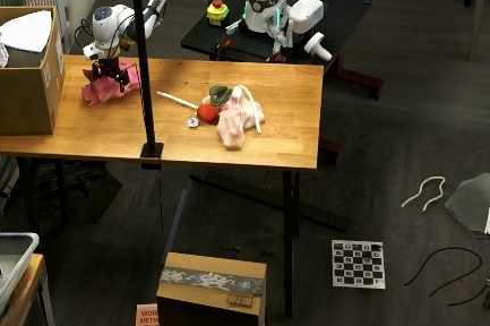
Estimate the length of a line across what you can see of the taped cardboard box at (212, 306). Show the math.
Physical size ≈ 35.1 cm
Edge pixels: (156, 299), (264, 313)
Size in pixels = √((264 - 156)² + (313 - 299)²) = 109 px
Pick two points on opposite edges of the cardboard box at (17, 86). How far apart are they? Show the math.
Physical size ≈ 50.2 cm
Edge pixels: (17, 7), (17, 135)
Size in pixels = 135 - 7 = 128 px
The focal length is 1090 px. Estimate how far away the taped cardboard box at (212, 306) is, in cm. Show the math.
Depth = focal length · physical size / size in pixels = 1090 · 35.1 / 109 = 351.0 cm
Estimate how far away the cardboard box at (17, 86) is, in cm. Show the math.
Depth = focal length · physical size / size in pixels = 1090 · 50.2 / 128 = 427.5 cm
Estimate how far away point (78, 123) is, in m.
4.082
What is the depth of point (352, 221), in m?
4.818
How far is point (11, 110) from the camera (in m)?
3.976
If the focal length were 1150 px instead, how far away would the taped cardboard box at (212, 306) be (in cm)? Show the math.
Depth = focal length · physical size / size in pixels = 1150 · 35.1 / 109 = 370.3 cm
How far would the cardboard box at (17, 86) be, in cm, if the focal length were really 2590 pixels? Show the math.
Depth = focal length · physical size / size in pixels = 2590 · 50.2 / 128 = 1015.8 cm
